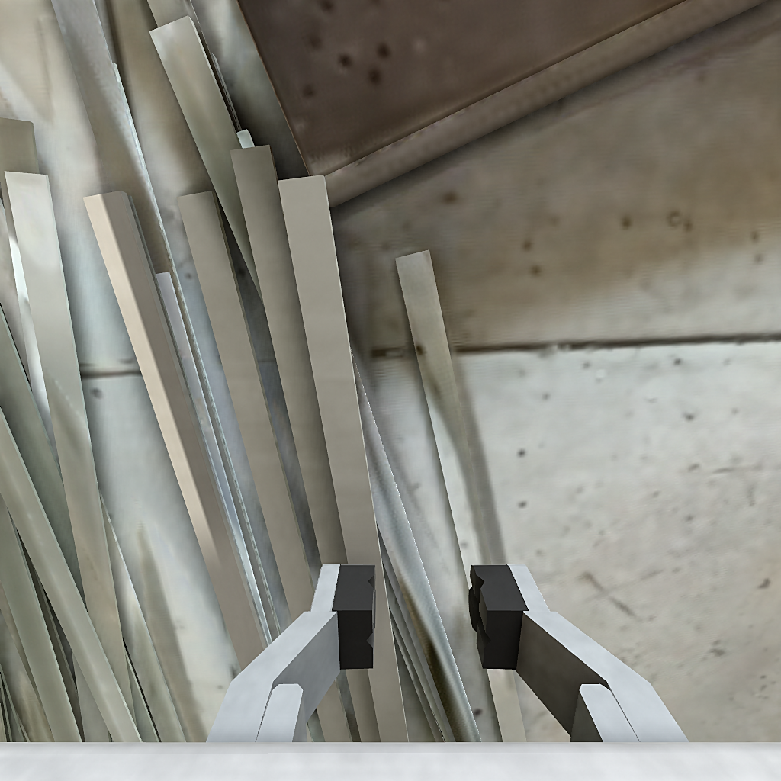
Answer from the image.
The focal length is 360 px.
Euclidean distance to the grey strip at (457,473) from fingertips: 4.8 cm
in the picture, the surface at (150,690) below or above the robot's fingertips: below
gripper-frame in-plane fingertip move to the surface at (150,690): left 12.4 cm and down 10.4 cm
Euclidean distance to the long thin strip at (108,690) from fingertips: 16.2 cm
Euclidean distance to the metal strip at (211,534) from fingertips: 8.4 cm
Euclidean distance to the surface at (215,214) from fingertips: 13.1 cm
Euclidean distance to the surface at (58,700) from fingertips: 19.0 cm
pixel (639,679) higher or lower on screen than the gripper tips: lower
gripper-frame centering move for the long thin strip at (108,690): left 13.2 cm and down 8.8 cm
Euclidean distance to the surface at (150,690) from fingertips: 16.8 cm
